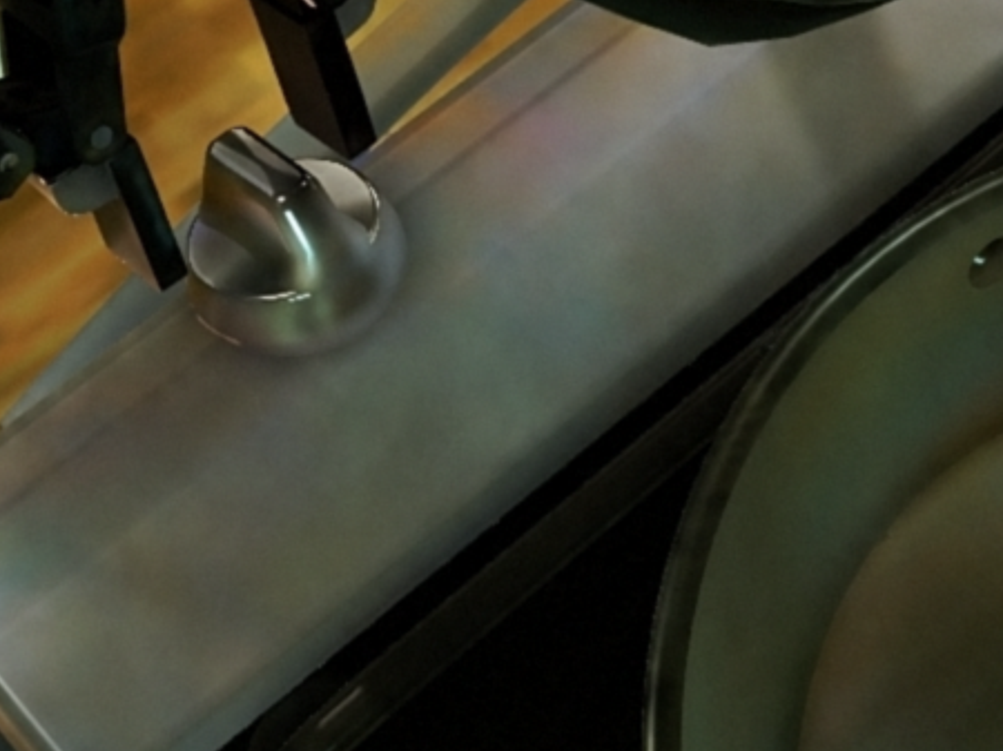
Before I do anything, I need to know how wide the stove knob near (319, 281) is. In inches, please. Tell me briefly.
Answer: Around 1.9 inches across.
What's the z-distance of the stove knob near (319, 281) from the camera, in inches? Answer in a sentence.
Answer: It's roughly 17.2 inches from the lens.
